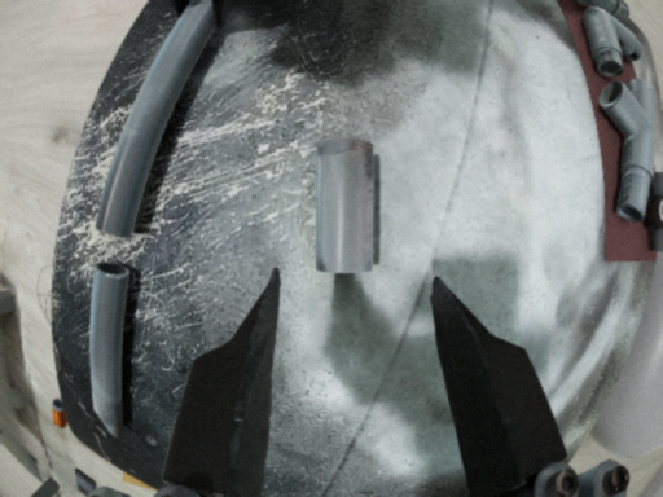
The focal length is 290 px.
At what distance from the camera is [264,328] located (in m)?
0.064

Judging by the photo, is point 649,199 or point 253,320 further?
point 649,199

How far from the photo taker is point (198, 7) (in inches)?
4.11

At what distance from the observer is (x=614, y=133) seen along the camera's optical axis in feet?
0.428

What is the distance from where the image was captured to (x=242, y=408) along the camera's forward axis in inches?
1.66

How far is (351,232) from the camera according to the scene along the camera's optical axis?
11.2 centimetres

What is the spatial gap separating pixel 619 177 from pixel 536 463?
222 mm

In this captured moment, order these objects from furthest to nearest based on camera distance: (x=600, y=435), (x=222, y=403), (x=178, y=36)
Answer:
(x=600, y=435)
(x=178, y=36)
(x=222, y=403)

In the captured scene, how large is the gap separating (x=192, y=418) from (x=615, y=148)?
0.887 feet

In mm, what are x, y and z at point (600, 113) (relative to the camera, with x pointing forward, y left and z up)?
(129, -194, 98)

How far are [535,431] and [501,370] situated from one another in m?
0.014

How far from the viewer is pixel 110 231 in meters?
0.113

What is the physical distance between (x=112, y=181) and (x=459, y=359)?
6.11 inches

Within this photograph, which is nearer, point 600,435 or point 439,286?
point 439,286

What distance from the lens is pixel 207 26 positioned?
11.3 cm

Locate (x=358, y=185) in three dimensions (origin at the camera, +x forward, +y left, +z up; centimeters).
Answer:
(11.1, -1.0, 2.4)

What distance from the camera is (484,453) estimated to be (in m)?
0.040
